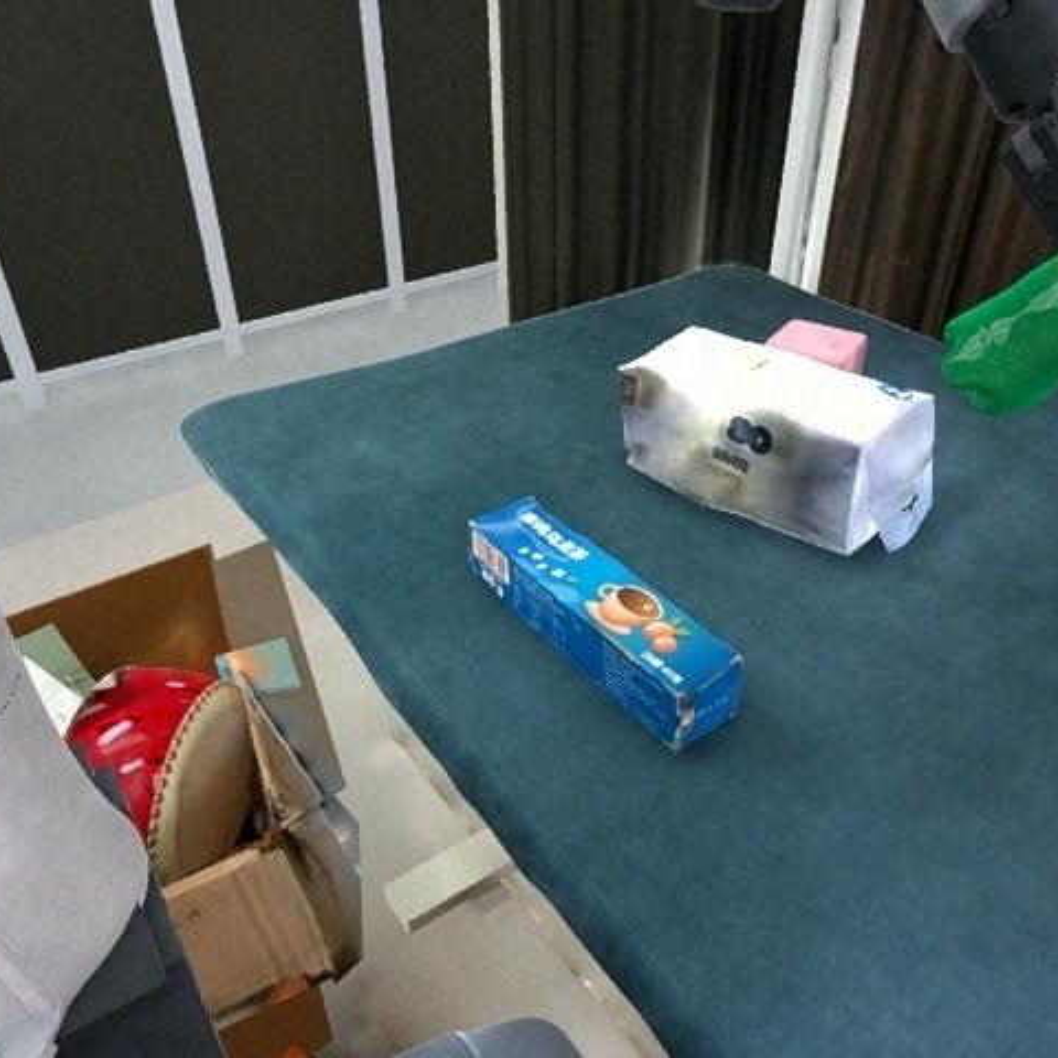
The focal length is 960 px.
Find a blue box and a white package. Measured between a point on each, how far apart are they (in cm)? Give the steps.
Blue box: at (673, 677), depth ≈ 52.6 cm
White package: at (704, 415), depth ≈ 70.9 cm
Offset across the image ≈ 17.1 cm
Depth offset = 70.9 − 52.6 = 18.3 cm
Total distance = √(offset across the image² + depth offset²) = √(17.1² + 18.3²) = 25.0 cm
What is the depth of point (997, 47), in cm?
46.5
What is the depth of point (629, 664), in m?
0.542
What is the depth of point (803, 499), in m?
0.685
